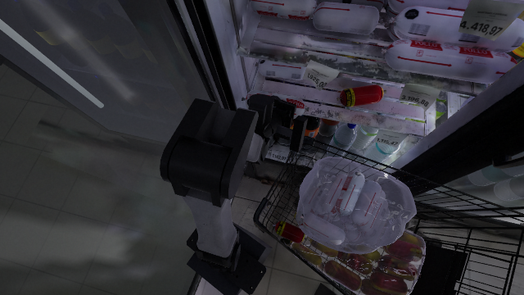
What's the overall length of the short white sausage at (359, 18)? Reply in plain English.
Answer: Estimated 18.5 cm.
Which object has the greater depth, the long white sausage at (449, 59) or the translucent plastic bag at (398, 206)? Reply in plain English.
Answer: The translucent plastic bag is farther.
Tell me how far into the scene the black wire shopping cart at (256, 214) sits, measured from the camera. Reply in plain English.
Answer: I'd say 84.6 cm.
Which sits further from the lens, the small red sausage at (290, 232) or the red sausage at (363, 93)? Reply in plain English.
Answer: The more distant is the small red sausage.
